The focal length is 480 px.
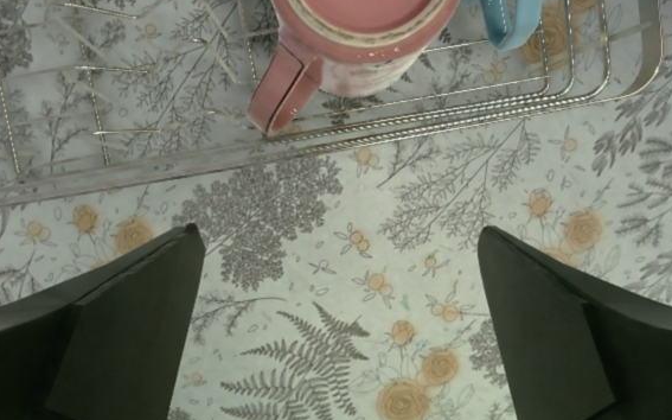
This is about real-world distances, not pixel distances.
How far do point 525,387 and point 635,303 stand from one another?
0.138 ft

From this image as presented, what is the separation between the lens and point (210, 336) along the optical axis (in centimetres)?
36.4

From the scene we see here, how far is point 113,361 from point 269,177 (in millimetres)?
258

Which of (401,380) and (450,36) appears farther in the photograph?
(401,380)

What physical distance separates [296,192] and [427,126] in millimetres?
123

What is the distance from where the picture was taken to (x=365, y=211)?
1.160 ft

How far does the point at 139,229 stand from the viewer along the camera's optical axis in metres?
0.356

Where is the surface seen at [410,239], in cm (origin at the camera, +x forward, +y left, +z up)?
(35.6, -5.6, -2.2)

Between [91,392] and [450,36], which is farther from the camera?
[450,36]

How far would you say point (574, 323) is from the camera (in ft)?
0.297

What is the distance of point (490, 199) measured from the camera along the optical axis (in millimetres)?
352

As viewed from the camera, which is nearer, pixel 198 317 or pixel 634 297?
pixel 634 297

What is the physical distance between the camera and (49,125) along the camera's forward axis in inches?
13.69

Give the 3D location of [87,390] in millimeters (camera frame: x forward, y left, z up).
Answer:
(90, 47, -34)

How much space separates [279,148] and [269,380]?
17.7 centimetres

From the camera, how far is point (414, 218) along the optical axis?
35.4 cm

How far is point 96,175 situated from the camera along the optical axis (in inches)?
11.67

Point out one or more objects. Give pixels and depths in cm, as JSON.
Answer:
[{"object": "metal wire dish rack", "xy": [647, 11], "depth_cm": 23.3}]
